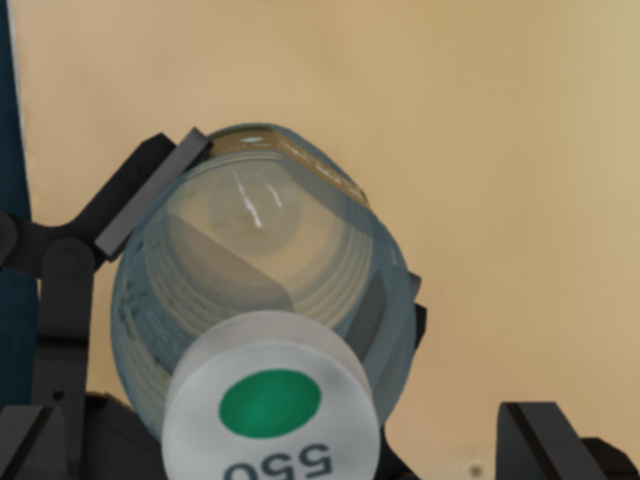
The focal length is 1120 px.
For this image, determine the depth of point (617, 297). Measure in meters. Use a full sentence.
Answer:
From the viewpoint of this photo, point (617, 297) is 0.391 meters away.
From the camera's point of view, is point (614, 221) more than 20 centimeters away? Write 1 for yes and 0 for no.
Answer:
1
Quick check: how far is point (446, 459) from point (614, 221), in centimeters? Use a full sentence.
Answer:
The segment joining point (446, 459) and point (614, 221) has a length of 10.2 centimeters.
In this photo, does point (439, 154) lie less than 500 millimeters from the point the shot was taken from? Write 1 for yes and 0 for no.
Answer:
1
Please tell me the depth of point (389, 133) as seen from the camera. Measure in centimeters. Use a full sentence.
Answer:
Along the camera's viewing axis, point (389, 133) is 37.6 centimeters out.
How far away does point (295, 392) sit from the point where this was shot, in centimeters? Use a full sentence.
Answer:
The camera is separated from point (295, 392) by 15.9 centimeters.
